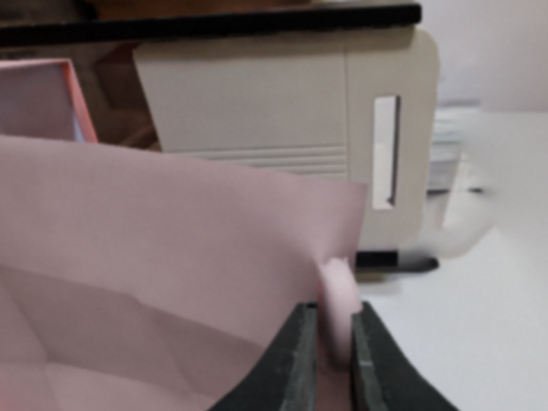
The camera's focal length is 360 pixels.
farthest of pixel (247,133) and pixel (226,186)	Pixel (247,133)
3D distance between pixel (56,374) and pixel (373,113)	36.2 cm
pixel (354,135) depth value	42.5 cm
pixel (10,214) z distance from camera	18.1 cm
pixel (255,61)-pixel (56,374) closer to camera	Pixel (56,374)
